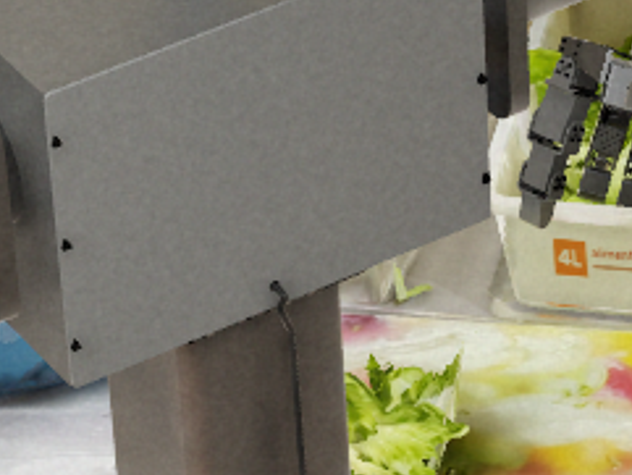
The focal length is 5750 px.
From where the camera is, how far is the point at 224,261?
3615 mm

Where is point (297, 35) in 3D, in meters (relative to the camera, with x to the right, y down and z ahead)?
(-0.011, -0.125, 3.556)

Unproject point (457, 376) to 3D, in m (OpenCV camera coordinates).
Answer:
(0.108, 0.106, 4.380)

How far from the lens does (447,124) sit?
3662 mm

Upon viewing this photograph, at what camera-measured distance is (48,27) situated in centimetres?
353.0

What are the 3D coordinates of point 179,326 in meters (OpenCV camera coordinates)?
(-0.086, 0.056, 3.622)

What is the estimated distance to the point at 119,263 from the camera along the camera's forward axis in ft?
11.706

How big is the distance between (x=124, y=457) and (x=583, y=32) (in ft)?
3.374

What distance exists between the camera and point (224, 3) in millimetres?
3541

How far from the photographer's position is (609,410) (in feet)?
14.501

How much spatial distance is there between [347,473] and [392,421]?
542 millimetres

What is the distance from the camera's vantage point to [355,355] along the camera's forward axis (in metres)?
4.493

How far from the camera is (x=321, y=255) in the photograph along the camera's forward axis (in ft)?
12.004

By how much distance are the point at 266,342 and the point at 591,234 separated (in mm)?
805

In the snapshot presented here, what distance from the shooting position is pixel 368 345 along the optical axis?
450.3 centimetres
